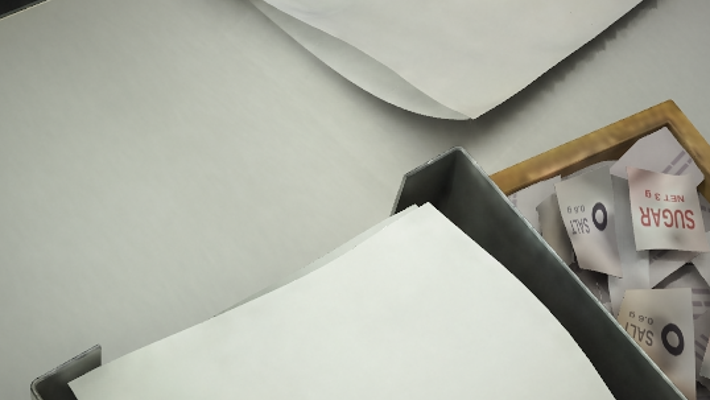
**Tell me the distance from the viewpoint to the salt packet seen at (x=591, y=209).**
Close to 47.5 centimeters.

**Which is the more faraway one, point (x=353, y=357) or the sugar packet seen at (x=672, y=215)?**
The farther one is the sugar packet seen at (x=672, y=215).

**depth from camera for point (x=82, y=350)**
Its depth is about 49.1 centimeters.

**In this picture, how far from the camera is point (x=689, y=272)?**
Somewhere near 48.2 centimeters.

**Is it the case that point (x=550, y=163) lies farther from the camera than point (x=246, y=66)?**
no

